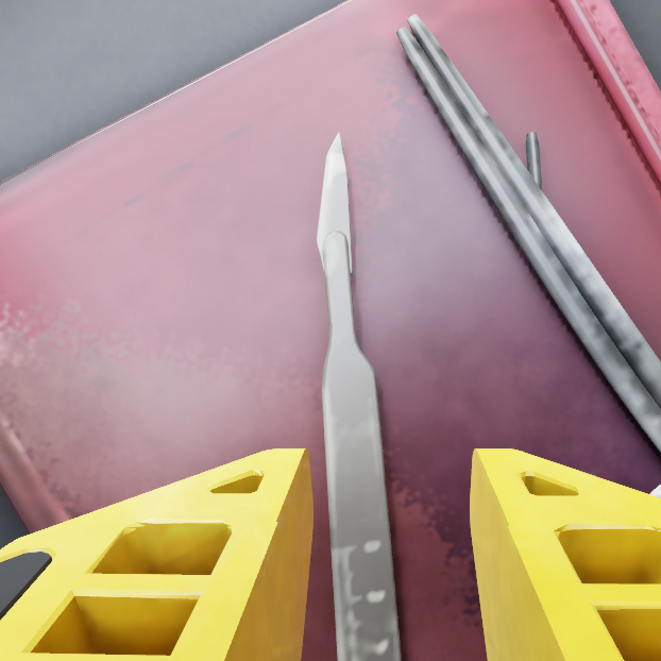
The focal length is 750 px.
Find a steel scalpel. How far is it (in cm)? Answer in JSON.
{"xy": [359, 561], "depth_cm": 14.1}
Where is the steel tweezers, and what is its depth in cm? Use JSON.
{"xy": [579, 297], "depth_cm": 14.0}
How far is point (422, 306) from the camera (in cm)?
14.3
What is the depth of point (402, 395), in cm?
14.3
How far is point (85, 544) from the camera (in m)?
0.071
